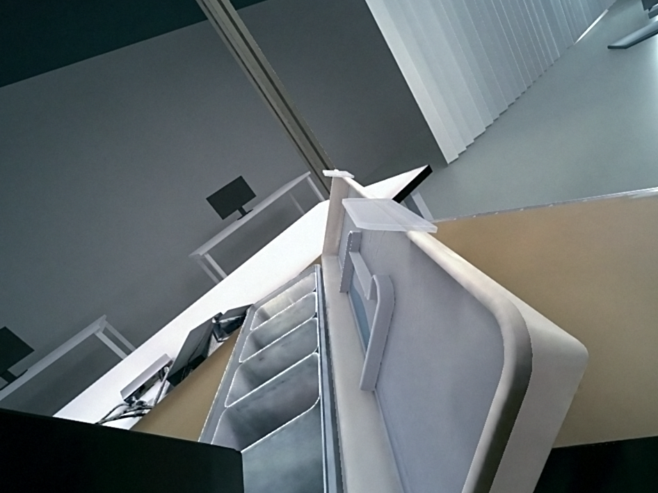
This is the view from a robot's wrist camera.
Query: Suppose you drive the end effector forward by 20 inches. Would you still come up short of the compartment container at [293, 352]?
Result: No
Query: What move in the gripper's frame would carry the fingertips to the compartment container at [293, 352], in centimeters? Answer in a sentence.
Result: In the end effector's own frame, reaching the compartment container at [293, 352] takes a move of 6.5 centimeters to the left, 7.7 centimeters down and 22.4 centimeters forward.
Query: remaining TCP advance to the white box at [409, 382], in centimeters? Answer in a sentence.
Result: For the fingertips to be even with the white box at [409, 382], the arm must advance 5.9 centimeters.
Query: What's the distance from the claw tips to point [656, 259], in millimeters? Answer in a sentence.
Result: The separation between the fingertips and point [656, 259] measures 311 millimeters.
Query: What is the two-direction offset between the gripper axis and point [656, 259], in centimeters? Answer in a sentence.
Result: Aligning the claw with point [656, 259] in the gripper's frame takes 23.8 centimeters to the right and 1.5 centimeters up.
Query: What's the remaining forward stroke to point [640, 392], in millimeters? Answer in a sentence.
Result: For the fingertips to be even with point [640, 392], the arm must advance 118 millimeters.
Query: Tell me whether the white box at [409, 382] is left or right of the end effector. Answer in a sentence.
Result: To grasp the white box at [409, 382], the jaws have to slide right.
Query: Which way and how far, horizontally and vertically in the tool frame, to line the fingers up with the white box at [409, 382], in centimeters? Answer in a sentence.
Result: To center the white box at [409, 382] on the tool axis, the gripper moves 1.5 centimeters to the right and 1.3 centimeters down.
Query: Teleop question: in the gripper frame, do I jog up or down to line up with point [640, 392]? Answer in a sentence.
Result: In the end effector's frame, pointing straight at point [640, 392] requires the gripper to move down.
